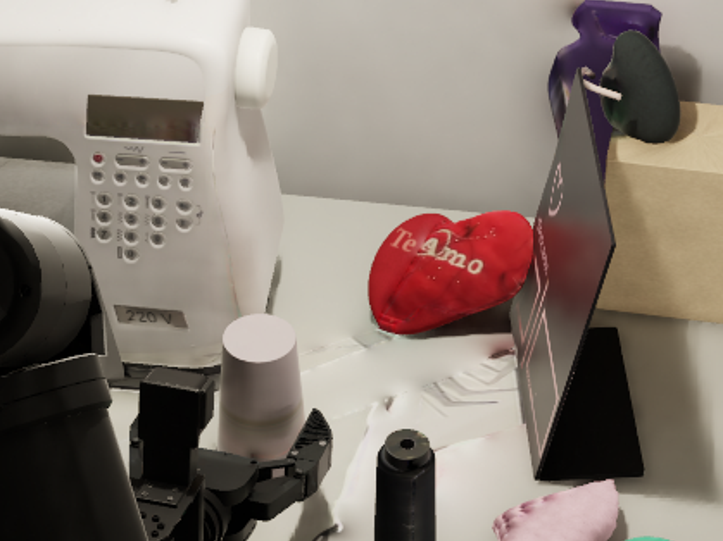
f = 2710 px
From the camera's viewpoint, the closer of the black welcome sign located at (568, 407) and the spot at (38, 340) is the spot at (38, 340).
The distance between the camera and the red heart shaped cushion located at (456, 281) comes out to 2.16 m.
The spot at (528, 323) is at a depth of 2.12 m.
